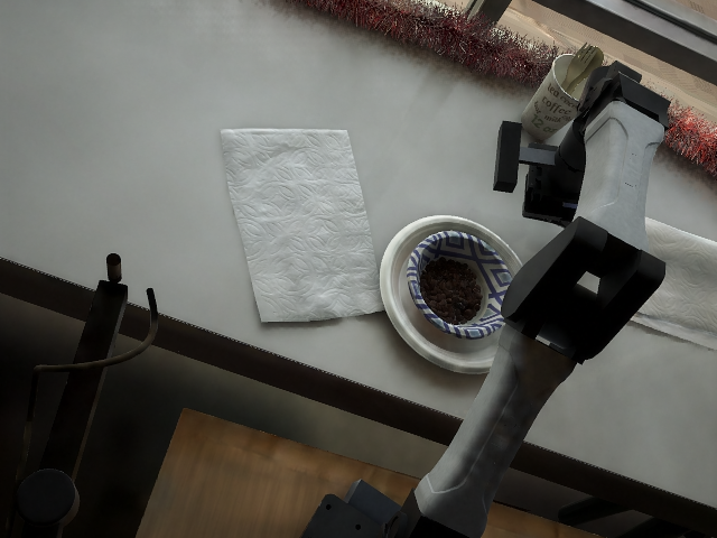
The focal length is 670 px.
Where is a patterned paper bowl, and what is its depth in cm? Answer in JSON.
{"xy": [474, 256], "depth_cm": 90.6}
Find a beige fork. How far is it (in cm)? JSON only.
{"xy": [576, 67], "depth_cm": 99.6}
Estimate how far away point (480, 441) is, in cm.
62.4
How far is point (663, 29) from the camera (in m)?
1.188
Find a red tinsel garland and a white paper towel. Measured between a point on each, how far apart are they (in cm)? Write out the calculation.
Red tinsel garland: pixel (445, 26), depth ≈ 105.6 cm
White paper towel: pixel (326, 224), depth ≈ 87.9 cm
Difference across the image ≈ 37.1 cm
Depth difference = 105.6 - 87.9 = 17.7 cm
Distance = √(difference across the image² + depth difference²) = √(37.1² + 17.7²) = 41.1 cm
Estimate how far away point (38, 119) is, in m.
0.819
